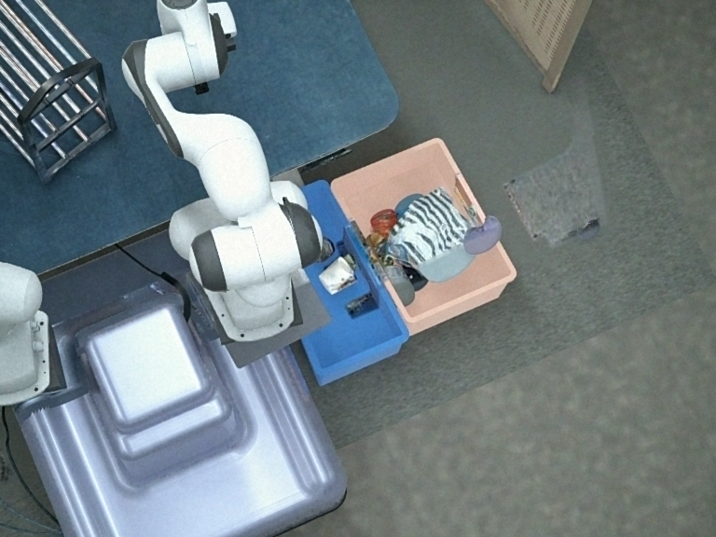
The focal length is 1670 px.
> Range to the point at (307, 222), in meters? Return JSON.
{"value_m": 2.72}
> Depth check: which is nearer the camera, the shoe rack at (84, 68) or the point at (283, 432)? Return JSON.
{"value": "shoe rack at (84, 68)"}
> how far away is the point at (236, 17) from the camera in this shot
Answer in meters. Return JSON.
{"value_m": 3.55}
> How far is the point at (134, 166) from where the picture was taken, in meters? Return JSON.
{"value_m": 3.45}
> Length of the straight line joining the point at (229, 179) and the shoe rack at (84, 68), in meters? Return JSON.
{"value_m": 0.56}
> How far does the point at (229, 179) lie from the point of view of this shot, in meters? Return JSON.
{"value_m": 2.68}
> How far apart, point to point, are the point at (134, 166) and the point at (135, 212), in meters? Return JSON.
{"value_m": 0.10}
